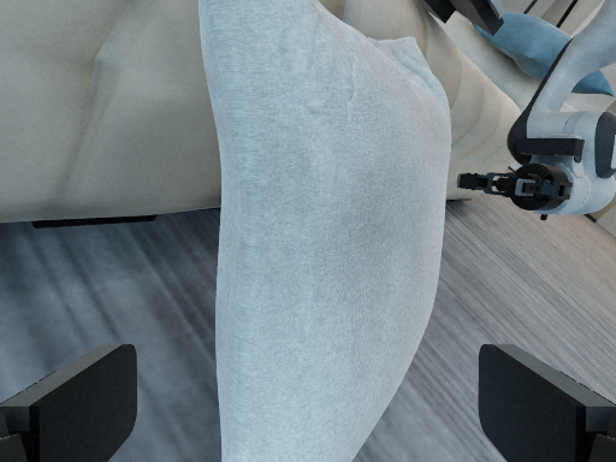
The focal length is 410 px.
Question: Let me know the depth of the white cushion located at (296, 164). Measure in cm. Round it. Reply in plain English.
Answer: The white cushion located at (296, 164) sits 20 cm from the camera.

Question: Camera-wise, the surface at (590, 306) or the surface at (392, 195), which is closer? Reply in plain English.
Answer: In the comparison between the surface at (590, 306) and the surface at (392, 195), the closer to the camera is the surface at (392, 195).

Question: Estimate depth: the surface at (574, 311). Measure in cm. Round it. Reply in plain English.
Answer: From the lens, the surface at (574, 311) is about 148 cm away.

